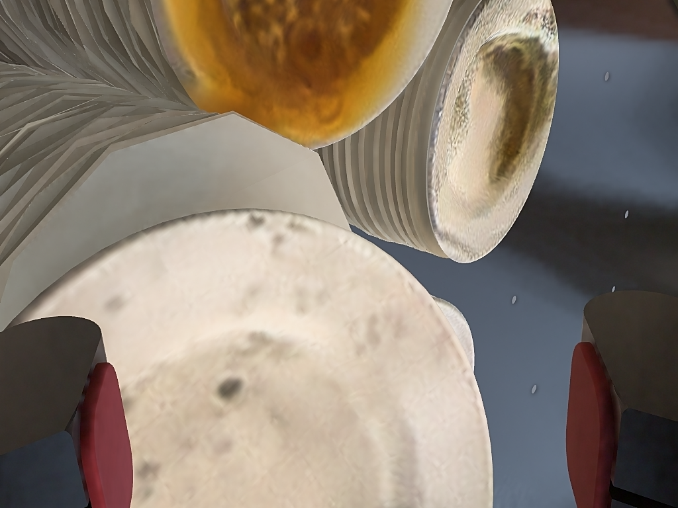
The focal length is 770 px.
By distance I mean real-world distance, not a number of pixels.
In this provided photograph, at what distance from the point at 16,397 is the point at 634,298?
130 mm

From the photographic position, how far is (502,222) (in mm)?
707

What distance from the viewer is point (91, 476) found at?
141mm

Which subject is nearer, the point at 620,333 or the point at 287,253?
the point at 620,333

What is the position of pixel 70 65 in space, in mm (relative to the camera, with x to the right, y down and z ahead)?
(-177, -124, 505)

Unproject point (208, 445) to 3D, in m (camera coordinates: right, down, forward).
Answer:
(-0.050, 0.073, 0.291)

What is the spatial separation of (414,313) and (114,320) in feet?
0.422

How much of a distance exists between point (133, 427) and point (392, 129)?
0.351 m

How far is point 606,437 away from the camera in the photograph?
138mm

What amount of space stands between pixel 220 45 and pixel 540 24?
14.25 inches

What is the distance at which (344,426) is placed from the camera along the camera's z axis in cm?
32.6

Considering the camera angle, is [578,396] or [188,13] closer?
[578,396]

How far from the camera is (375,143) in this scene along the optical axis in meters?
0.580

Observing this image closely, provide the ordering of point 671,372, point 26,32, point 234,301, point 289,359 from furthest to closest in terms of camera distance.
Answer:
point 26,32
point 289,359
point 234,301
point 671,372

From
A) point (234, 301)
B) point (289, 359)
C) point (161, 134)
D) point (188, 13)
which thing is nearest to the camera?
point (234, 301)

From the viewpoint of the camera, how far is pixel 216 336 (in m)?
0.286

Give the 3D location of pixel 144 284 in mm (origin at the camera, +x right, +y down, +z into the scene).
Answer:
(-66, 10, 259)

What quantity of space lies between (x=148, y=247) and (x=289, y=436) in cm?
10.4

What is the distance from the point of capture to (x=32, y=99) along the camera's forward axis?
39.7 centimetres

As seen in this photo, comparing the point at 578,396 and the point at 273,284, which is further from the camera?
the point at 273,284

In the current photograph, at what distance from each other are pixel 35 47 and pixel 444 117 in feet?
0.949

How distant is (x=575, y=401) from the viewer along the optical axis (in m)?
0.161

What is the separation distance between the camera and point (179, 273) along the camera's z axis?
0.875ft
